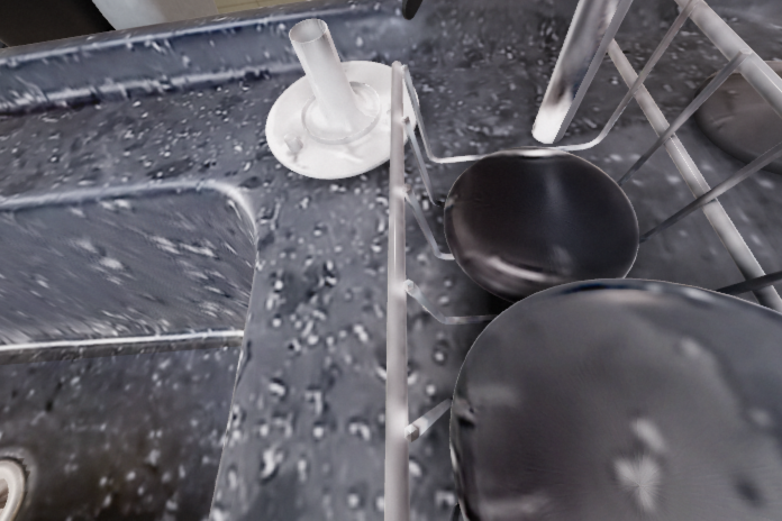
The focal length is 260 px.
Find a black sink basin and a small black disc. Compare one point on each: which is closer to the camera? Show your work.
Black sink basin: pixel (55, 284), depth ≈ 18.5 cm
Small black disc: pixel (502, 245), depth ≈ 8.1 cm
Depths: 8.1 < 18.5
Closer to the camera: small black disc
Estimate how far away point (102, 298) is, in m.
0.195
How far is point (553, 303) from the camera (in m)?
0.061
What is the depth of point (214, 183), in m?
0.142
